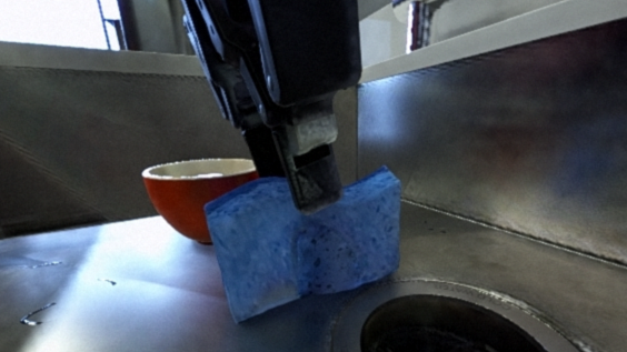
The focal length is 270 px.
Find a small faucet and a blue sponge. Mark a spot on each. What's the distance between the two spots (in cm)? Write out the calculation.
Small faucet: pixel (418, 0), depth ≈ 29.8 cm
Blue sponge: pixel (288, 265), depth ≈ 14.7 cm
Difference across the image ≈ 29.0 cm
Depth difference = 29.8 − 14.7 = 15.1 cm
Total distance = √(difference across the image² + depth difference²) = √(29.0² + 15.1²) = 32.7 cm
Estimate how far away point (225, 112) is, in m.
0.16
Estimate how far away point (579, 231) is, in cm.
18.9
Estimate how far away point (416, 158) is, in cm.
30.7
